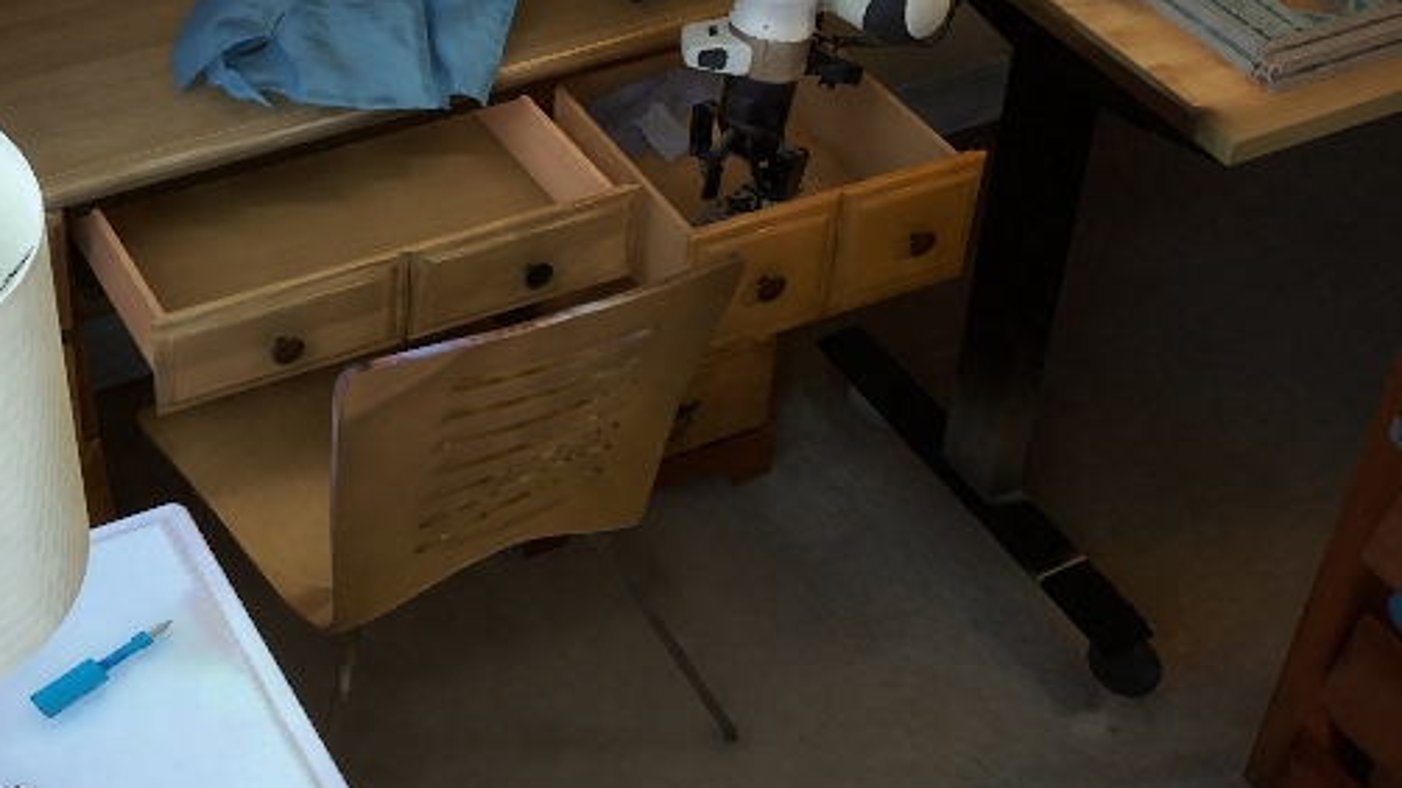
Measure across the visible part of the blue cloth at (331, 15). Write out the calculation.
Physical size ≈ 34.6 cm
Edge pixels: (187, 15), (513, 15)
Size in the image = 513 − 187 = 326 px
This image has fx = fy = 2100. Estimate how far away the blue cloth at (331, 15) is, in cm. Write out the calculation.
Depth = focal length × physical size / size in the image = 2100 × 34.6 / 326 = 222.9 cm
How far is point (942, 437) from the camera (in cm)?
271.5
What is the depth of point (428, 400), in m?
1.80
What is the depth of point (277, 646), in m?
2.57
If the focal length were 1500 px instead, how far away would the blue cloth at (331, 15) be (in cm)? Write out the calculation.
Depth = focal length × physical size / size in the image = 1500 × 34.6 / 326 = 159.2 cm
